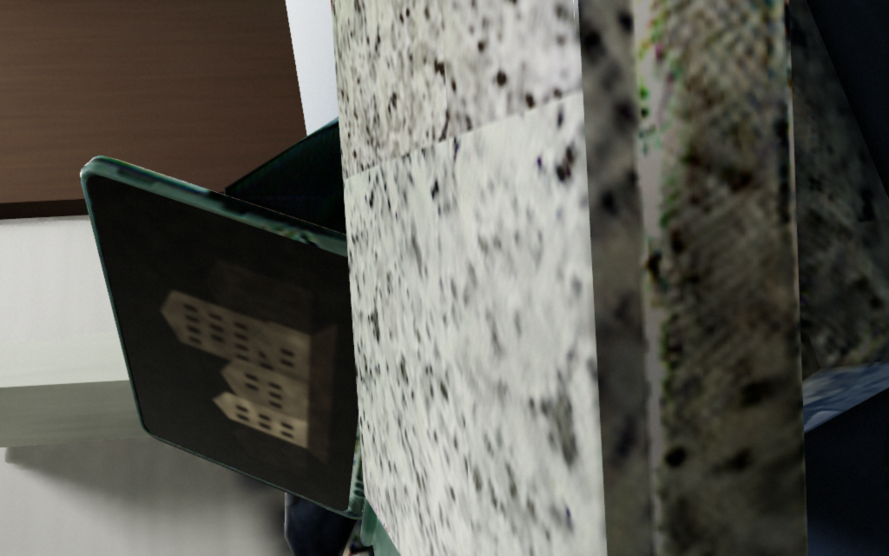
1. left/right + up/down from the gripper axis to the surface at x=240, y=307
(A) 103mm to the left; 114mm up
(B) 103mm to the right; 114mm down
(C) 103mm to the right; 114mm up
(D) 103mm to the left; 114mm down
(D) 103mm to the left; 114mm down
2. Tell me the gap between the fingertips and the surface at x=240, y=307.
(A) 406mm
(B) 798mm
(A) 406mm
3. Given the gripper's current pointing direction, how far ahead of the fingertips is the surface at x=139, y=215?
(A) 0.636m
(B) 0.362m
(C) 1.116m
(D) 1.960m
(B) 0.362m
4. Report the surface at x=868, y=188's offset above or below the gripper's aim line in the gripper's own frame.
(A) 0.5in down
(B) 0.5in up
(B) 0.5in up
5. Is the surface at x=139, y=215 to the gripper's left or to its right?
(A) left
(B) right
(A) left
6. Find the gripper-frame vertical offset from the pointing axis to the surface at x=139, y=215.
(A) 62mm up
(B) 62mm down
(B) 62mm down
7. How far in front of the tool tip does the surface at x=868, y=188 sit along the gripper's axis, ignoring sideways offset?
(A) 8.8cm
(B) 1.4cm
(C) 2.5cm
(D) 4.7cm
(D) 4.7cm
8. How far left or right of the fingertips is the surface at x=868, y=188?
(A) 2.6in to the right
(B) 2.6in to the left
(A) 2.6in to the right
